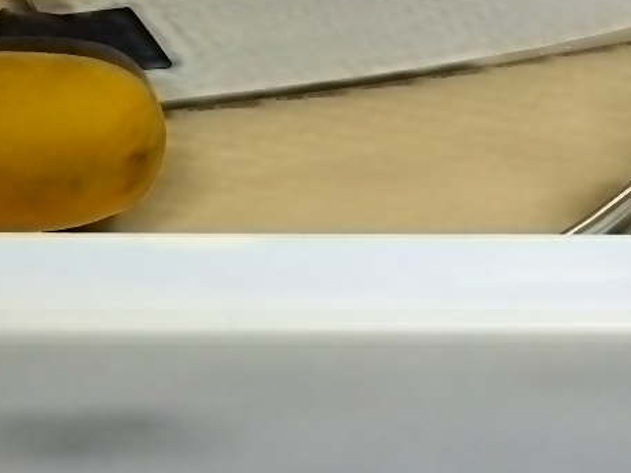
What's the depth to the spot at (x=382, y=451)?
Approximately 47.7 centimetres.
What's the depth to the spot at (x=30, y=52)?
Approximately 63.8 centimetres.
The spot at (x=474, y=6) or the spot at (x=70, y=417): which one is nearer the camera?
The spot at (x=70, y=417).
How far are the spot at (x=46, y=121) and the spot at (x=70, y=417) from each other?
Approximately 16.8 centimetres.
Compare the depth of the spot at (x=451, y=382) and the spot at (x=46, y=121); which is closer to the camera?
The spot at (x=451, y=382).
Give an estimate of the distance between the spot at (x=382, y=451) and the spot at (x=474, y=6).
Approximately 23.7 centimetres.
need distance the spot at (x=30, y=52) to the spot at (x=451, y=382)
Approximately 17.8 centimetres.
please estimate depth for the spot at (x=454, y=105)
Approximately 68.8 centimetres.
